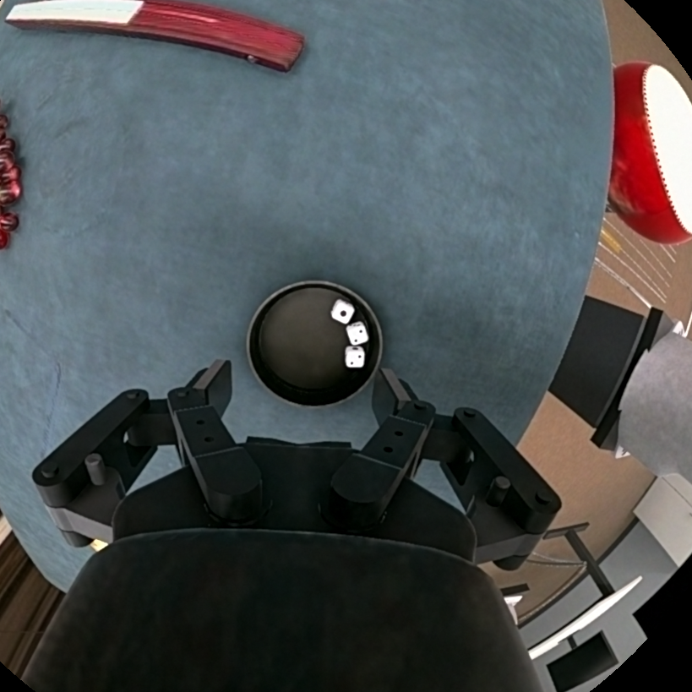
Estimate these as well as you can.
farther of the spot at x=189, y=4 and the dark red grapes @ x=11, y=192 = The dark red grapes @ x=11, y=192.
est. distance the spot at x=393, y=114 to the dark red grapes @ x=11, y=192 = 0.300 meters.
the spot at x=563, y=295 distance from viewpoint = 0.215 meters.
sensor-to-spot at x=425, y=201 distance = 0.181 meters.
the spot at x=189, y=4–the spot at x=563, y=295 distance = 0.359 meters.
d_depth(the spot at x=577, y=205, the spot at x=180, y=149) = 0.039 meters.
